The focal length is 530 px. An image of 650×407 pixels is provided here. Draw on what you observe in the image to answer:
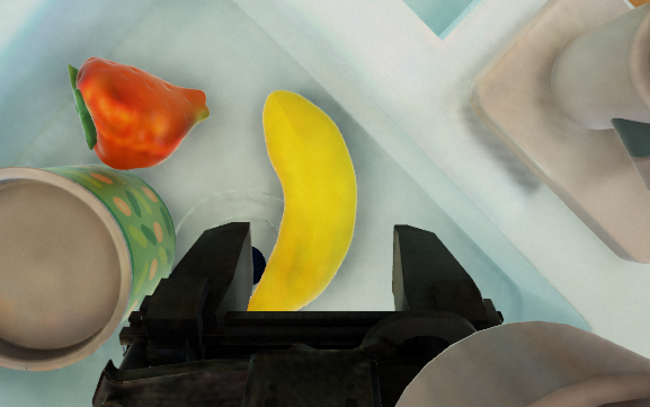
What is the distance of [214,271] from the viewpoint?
0.147 metres

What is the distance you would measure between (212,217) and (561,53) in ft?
0.472

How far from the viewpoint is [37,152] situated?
220 mm

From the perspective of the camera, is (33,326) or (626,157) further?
(33,326)

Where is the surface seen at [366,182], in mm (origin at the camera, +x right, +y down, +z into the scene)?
(17, -9, 222)

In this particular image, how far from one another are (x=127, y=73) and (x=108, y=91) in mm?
12

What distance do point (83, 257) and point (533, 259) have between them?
14.4 cm

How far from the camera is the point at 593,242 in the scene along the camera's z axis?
6.53 inches

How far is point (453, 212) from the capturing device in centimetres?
20.5

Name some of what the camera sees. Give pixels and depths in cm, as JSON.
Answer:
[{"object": "red toy strawberry", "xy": [144, 136], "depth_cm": 18.1}, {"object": "yellow banana", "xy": [295, 265], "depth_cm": 19.6}]

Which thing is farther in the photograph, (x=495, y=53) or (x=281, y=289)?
(x=281, y=289)

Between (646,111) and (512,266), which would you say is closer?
(646,111)

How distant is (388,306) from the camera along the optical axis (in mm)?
228

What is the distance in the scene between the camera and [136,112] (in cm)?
17.7

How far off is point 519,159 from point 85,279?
0.473 feet

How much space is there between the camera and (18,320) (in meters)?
0.177

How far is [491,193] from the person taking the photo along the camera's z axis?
0.164 metres

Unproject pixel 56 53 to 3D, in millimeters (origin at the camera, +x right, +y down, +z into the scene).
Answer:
(-92, -51, 187)
